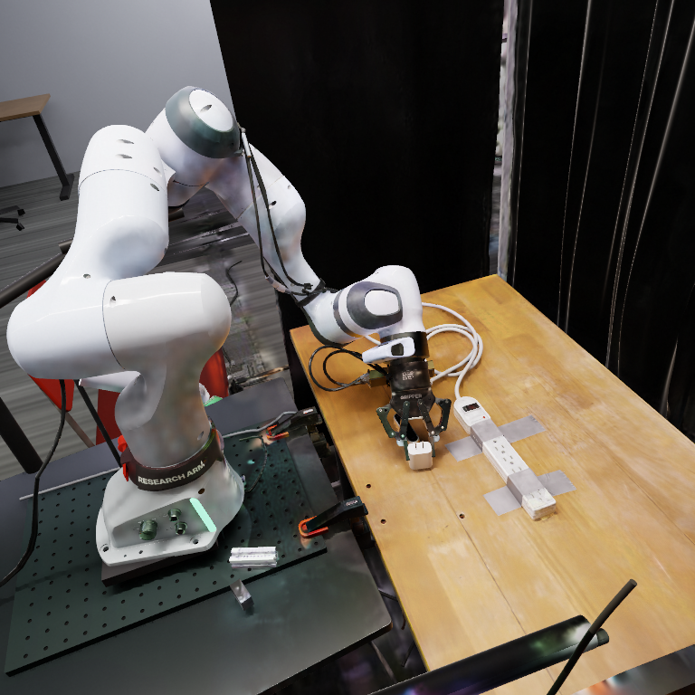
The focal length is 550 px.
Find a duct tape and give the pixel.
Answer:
(514, 486)

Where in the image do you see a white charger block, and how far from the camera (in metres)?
(421, 452), 0.989 metres

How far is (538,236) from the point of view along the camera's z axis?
4.595ft

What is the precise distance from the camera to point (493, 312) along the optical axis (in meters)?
1.389

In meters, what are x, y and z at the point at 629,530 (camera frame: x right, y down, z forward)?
(0.443, 0.288, 0.871)

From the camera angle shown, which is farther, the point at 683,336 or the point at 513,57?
the point at 513,57

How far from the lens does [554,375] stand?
1.179 metres

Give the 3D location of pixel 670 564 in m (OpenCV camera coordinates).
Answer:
(0.478, 0.321, 0.820)

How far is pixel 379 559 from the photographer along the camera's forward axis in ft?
5.606

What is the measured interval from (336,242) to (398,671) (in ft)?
3.680

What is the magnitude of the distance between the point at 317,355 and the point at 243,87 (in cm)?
60.0

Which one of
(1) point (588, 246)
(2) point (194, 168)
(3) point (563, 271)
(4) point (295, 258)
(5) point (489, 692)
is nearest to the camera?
(5) point (489, 692)

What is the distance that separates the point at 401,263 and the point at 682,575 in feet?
3.085

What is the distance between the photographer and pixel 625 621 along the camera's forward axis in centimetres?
76.3

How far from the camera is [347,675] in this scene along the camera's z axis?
57.16 inches

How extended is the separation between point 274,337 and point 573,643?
2.449 m

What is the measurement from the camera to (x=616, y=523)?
88.3 centimetres

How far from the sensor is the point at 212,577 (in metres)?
0.793

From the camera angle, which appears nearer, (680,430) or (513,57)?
(680,430)
